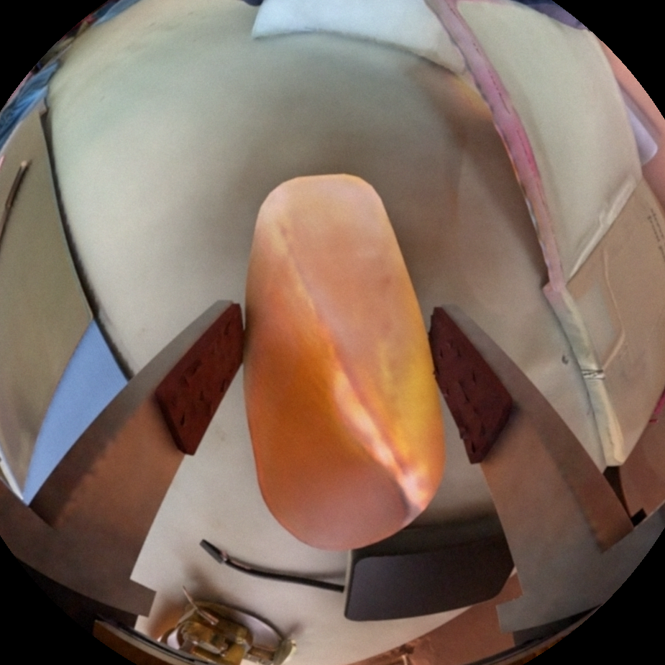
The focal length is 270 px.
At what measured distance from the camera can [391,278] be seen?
7.1 centimetres

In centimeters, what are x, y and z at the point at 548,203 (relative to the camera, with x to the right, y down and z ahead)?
(9.3, -5.4, 8.1)

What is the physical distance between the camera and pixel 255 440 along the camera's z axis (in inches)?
2.73

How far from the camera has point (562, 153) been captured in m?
0.074

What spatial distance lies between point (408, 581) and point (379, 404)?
0.361ft

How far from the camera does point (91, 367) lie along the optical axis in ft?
0.382

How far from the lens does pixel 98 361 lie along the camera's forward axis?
4.57 inches

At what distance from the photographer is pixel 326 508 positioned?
66mm

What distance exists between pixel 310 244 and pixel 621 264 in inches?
7.51

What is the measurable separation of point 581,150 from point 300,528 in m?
0.211

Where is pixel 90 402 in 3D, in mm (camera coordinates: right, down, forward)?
(-148, 45, 115)

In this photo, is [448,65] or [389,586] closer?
[389,586]

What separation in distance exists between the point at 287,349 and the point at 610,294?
17.5 cm

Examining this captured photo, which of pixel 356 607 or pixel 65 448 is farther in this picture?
pixel 65 448

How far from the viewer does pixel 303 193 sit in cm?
7.7

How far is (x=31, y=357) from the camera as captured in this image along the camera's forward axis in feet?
0.385
